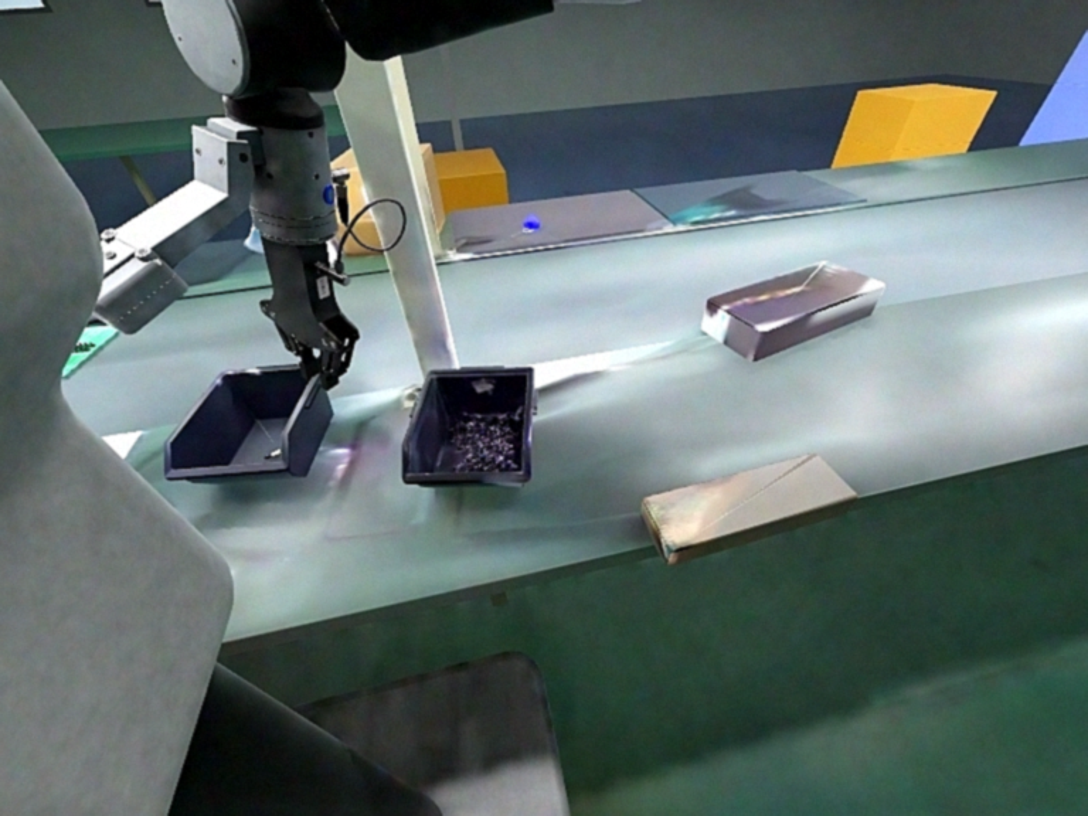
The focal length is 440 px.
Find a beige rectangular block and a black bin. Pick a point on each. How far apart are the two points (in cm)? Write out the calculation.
Beige rectangular block: at (730, 519), depth ~ 40.6 cm
Black bin: at (429, 463), depth ~ 47.9 cm
Gap in the image plane ~ 30.2 cm
Depth gap = 47.9 - 40.6 = 7.3 cm
Total distance = sqrt(gap in the image plane**2 + depth gap**2) = sqrt(30.2**2 + 7.3**2) = 31.1 cm
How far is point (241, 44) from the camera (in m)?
0.228
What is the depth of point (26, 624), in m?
0.123
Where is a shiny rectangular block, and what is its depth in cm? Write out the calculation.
Location: (798, 305)
Edge pixels: (711, 336), (879, 280)
Apparent span = sqrt((879 - 711)**2 + (336 - 280)**2) = 177 px
True span ~ 27.4 cm
Distance = focal length * true span / apparent span = 440 * 27.4 / 177 = 68.1 cm
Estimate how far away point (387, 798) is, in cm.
42.9
